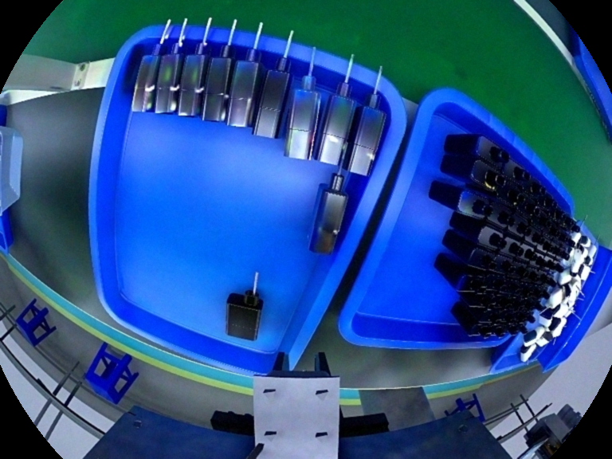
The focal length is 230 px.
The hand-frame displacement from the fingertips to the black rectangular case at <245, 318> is 6.9 cm to the left, 1.1 cm down and 11.3 cm forward.
